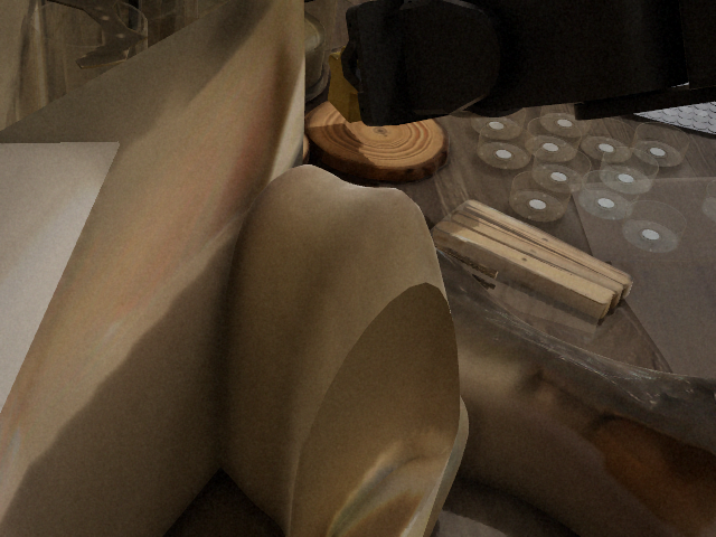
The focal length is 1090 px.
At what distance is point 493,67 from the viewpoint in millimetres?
500

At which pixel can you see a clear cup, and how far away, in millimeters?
(502, 142), 747 millimeters

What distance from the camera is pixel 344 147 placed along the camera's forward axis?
27.87 inches

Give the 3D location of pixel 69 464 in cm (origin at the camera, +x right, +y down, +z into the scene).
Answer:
(-9.7, 6.6, 36.8)

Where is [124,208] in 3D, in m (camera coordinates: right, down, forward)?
(-0.074, -0.019, 0.345)

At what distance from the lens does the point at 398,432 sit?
1.229 feet

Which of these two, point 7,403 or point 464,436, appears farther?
point 464,436

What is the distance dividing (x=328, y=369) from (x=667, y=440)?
180mm

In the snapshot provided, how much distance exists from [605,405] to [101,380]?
0.725 ft

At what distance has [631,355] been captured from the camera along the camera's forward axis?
589 millimetres

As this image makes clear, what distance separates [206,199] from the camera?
0.391 m

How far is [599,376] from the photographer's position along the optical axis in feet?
1.589

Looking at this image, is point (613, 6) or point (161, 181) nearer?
point (161, 181)

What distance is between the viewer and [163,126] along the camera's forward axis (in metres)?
0.351

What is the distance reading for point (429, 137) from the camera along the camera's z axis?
2.393 ft

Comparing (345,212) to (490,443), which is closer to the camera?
(345,212)

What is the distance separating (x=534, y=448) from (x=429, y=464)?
116 mm
